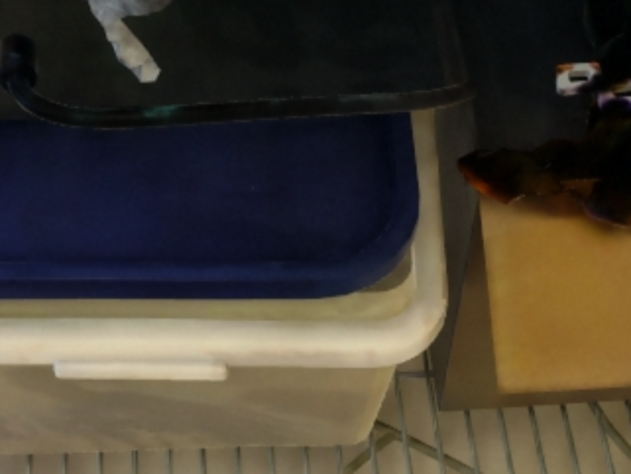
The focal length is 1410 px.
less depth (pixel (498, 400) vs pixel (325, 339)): pixel (325, 339)
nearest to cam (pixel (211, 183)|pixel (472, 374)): pixel (211, 183)
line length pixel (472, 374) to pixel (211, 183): 8.6 inches
